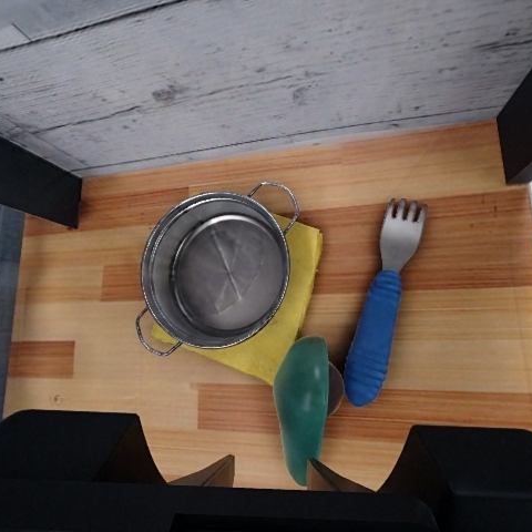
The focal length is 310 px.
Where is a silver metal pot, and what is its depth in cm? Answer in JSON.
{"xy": [201, 279], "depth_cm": 22.5}
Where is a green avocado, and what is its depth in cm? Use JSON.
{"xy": [304, 407], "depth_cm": 15.4}
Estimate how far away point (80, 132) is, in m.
0.21
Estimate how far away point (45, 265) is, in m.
0.27
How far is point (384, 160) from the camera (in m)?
0.22
